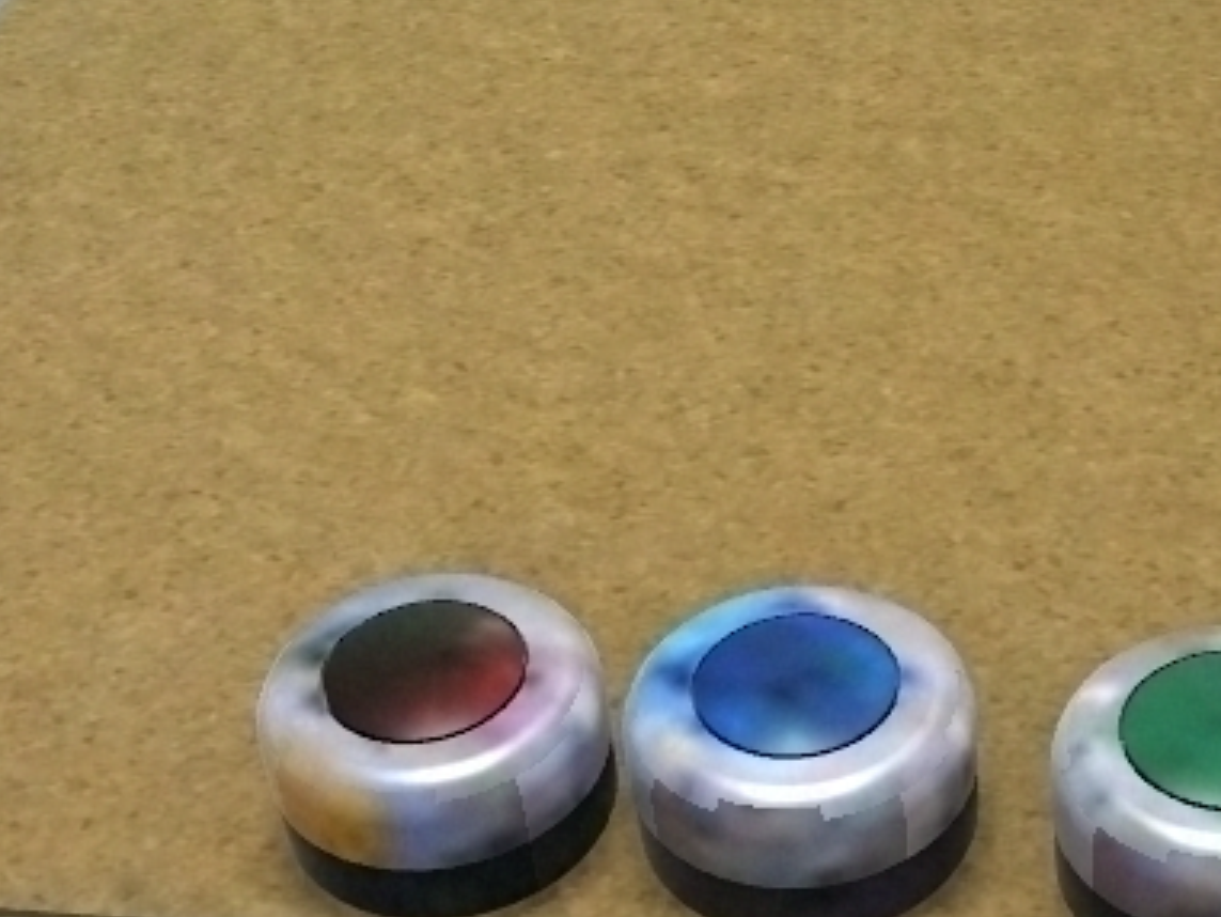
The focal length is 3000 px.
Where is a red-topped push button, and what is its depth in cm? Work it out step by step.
Position in the image: (507, 803)
Endpoints: (272, 789), (608, 705)
Size in pixels = sqrt((608 - 272)^2 + (789 - 705)^2) = 346 px
Physical size ≈ 6.9 cm
Distance from the camera = focal length * physical size / size in pixels = 3000 * 6.9 / 346 = 59.8 cm
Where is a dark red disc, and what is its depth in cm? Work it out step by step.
Position in the image: (395, 665)
Endpoints: (323, 673), (525, 673)
Size in pixels = 525 - 323 = 202 px
Physical size ≈ 4.1 cm
Distance from the camera = focal length * physical size / size in pixels = 3000 * 4.1 / 202 = 60.9 cm
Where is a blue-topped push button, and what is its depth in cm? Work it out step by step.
Position in the image: (786, 835)
Endpoints: (628, 768), (977, 757)
Size in pixels = sqrt((977 - 628)^2 + (768 - 757)^2) = 349 px
Physical size ≈ 6.9 cm
Distance from the camera = focal length * physical size / size in pixels = 3000 * 6.9 / 349 = 59.3 cm
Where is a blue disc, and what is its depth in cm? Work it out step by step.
Position in the image: (741, 681)
Endpoints: (695, 687), (897, 687)
Size in pixels = 897 - 695 = 202 px
Physical size ≈ 4.0 cm
Distance from the camera = focal length * physical size / size in pixels = 3000 * 4.0 / 202 = 59.4 cm
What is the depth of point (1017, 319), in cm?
74.6
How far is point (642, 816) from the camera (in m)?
0.60
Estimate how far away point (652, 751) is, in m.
0.59
